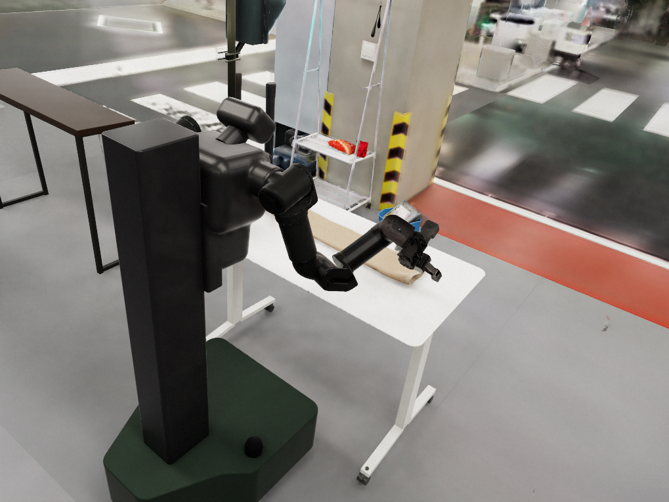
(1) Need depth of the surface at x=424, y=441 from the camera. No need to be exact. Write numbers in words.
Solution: two hundred thirty-eight centimetres
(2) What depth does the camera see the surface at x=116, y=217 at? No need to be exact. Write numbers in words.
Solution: one hundred thirty-seven centimetres
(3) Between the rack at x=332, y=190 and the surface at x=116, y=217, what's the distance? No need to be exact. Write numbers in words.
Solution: two hundred ninety-nine centimetres
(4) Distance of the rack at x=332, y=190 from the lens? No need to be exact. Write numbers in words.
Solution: four hundred twenty-eight centimetres
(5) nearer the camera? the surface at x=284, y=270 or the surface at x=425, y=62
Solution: the surface at x=284, y=270
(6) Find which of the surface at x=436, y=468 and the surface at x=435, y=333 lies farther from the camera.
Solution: the surface at x=435, y=333
